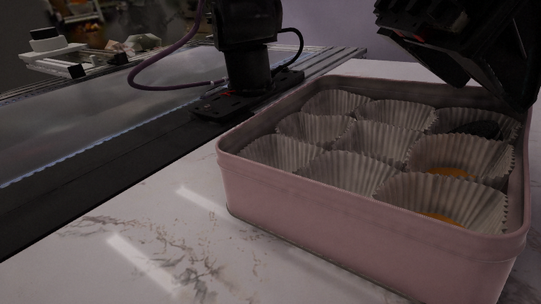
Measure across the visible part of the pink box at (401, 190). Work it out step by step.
Physical span: about 17.8 cm
Edges: (221, 175), (530, 202)
Span in the image = sqrt((530 - 221)^2 + (202 - 175)^2) = 310 px
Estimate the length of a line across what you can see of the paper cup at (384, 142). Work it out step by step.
Physical span: about 5.5 cm
Edges: (346, 130), (412, 152)
Span in the image = sqrt((412 - 346)^2 + (152 - 130)^2) = 70 px
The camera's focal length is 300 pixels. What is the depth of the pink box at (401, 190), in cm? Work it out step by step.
Depth = focal length * physical span / span in the image = 300 * 17.8 / 310 = 17.2 cm
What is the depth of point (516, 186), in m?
0.176
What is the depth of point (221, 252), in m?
0.202
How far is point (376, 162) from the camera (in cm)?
21.3
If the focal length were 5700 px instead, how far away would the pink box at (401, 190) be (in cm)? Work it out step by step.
Depth = focal length * physical span / span in the image = 5700 * 17.8 / 310 = 327.3 cm
